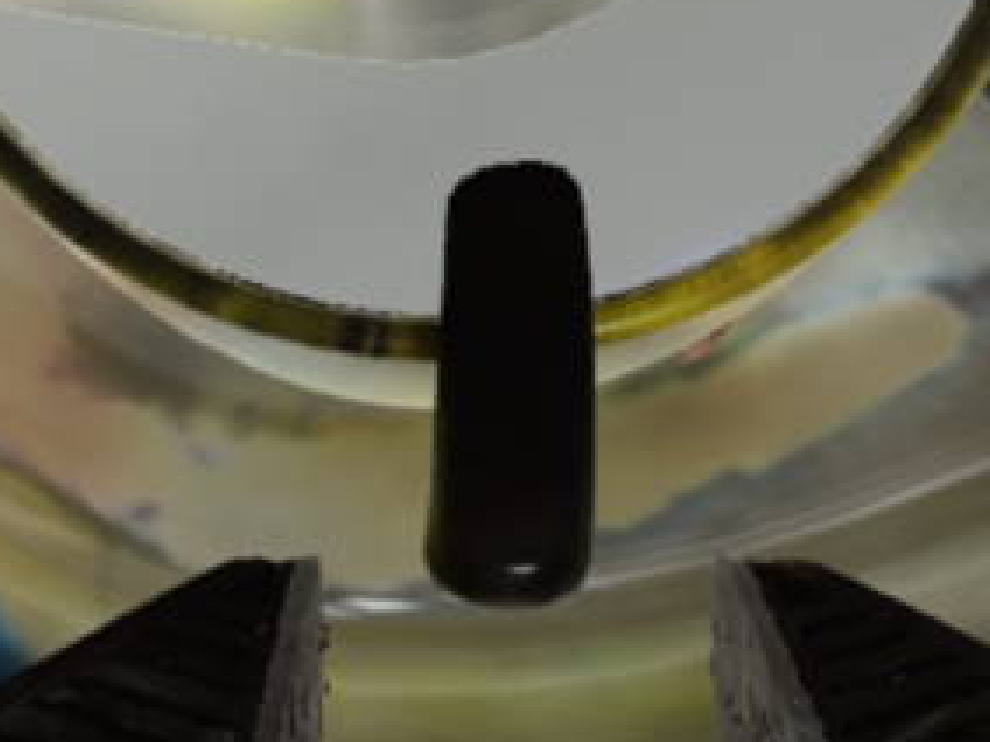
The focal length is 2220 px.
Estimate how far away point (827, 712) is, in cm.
10.8
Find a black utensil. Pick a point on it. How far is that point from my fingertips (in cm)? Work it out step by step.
Where the fingertips would meet: at (517, 611), depth ~ 13.2 cm
Black utensil: at (543, 526), depth ~ 13.7 cm
Forward = object depth - fingertip depth = 13.7 - 13.2 = 0.5 cm
Right of the fingertips ~ 0.2 cm
Down from the fingertips ~ -0.4 cm
Total distance = sqrt(forward**2 + right**2 + down**2) = sqrt(0.5**2 + 0.2**2 + (-0.4)**2) = 0.7 cm
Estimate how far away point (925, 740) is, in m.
0.106
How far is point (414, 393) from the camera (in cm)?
18.7
